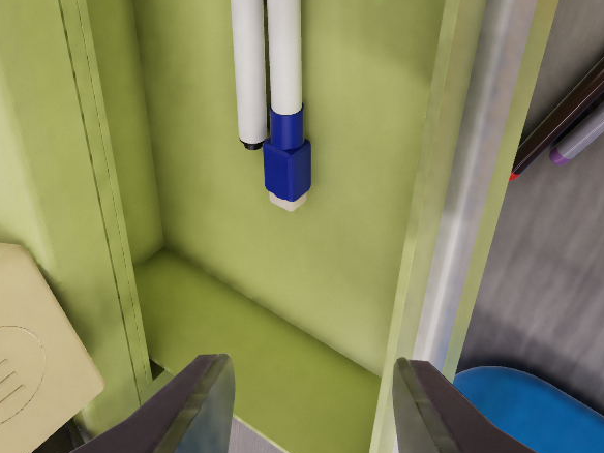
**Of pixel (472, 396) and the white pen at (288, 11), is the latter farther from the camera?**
nope

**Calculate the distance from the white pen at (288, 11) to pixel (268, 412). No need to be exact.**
The estimated distance from pixel (268, 412) to the white pen at (288, 11) is 6 inches.

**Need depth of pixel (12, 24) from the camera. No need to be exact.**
Relative to the camera, pixel (12, 24) sits at a depth of 7 inches.

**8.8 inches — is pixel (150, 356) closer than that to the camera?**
nope

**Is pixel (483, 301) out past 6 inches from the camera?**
yep

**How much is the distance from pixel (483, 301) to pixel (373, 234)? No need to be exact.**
The vector from pixel (483, 301) to pixel (373, 234) has a length of 6 inches.

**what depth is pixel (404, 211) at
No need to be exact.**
The range from the camera to pixel (404, 211) is 10 inches.

